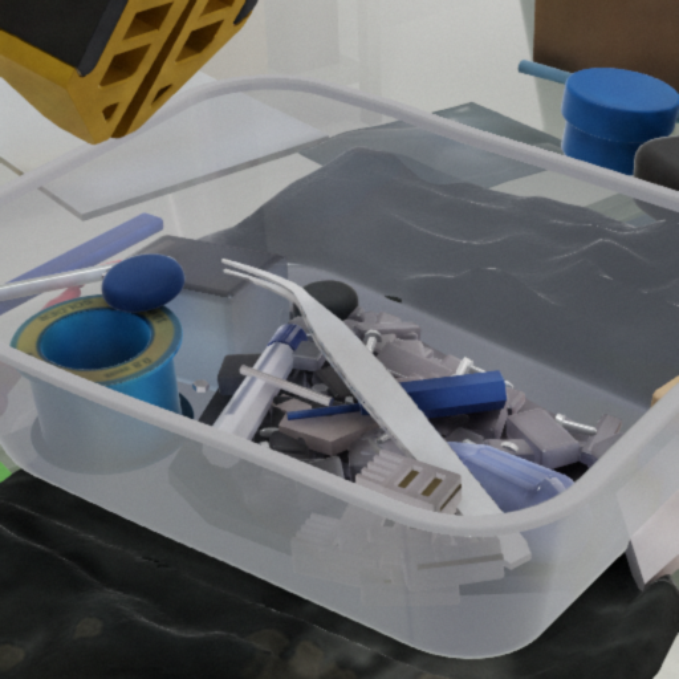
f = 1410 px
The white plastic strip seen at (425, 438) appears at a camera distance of 30.2 cm.
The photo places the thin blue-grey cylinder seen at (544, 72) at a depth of 55.3 cm.
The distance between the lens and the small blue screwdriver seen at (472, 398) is 32.1 cm.
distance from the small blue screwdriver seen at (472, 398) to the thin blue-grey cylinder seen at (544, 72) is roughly 26.6 cm
